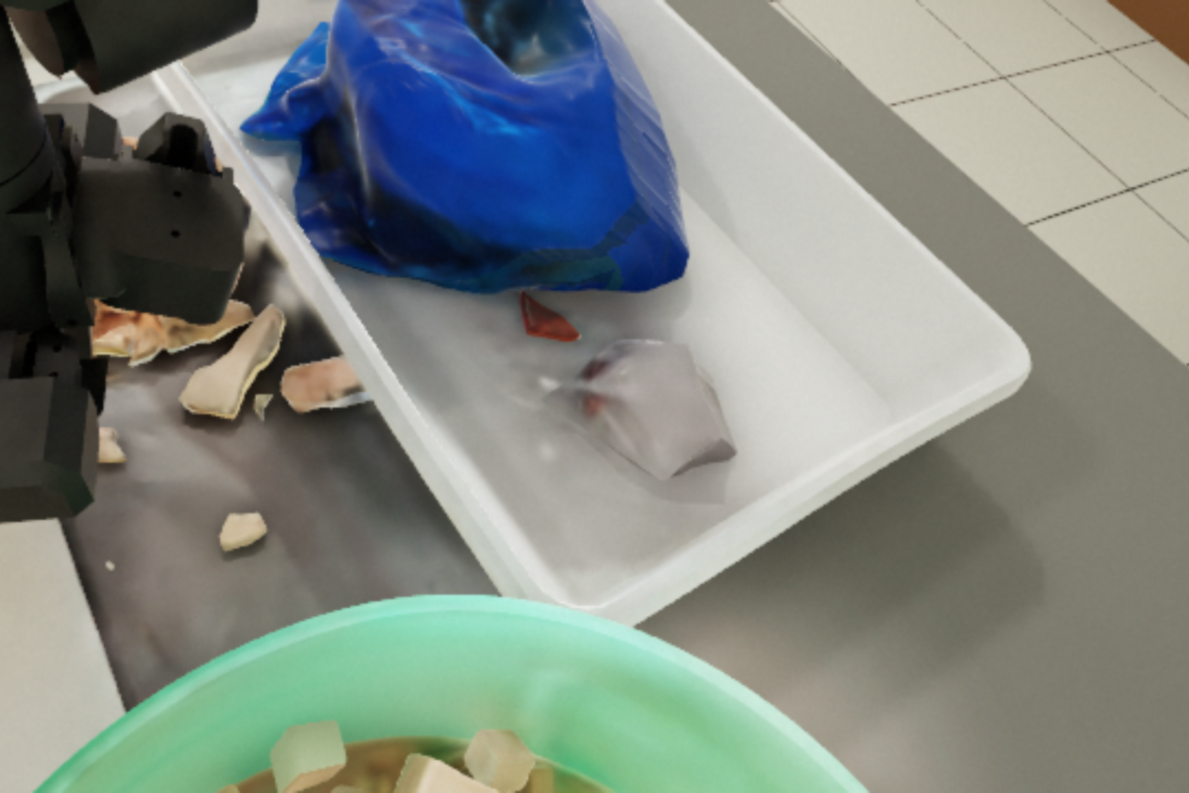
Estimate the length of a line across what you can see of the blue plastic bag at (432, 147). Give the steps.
Real size ≈ 21.5 cm
Endpoints: (302, 147), (668, 147)
Size in the image = 668 - 302 = 366 px
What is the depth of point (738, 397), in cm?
55.5
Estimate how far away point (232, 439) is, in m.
0.485
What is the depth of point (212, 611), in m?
0.434
